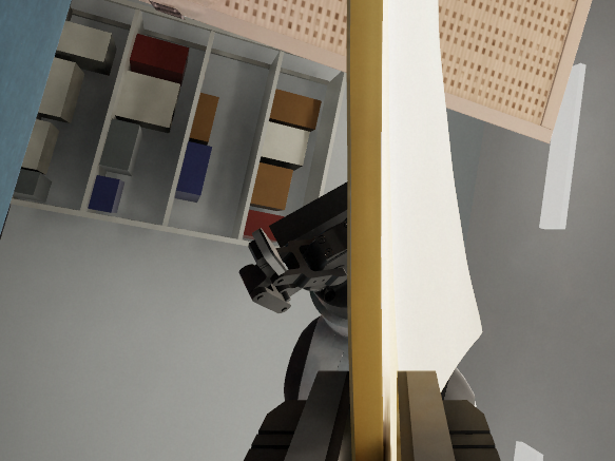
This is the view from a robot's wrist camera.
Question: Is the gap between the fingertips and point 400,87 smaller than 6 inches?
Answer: yes

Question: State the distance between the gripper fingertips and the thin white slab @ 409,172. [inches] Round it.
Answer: 3 inches

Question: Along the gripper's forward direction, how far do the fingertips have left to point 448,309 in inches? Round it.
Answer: 4 inches

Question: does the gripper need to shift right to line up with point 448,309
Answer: yes

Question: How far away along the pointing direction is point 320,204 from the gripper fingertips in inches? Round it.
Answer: 17 inches

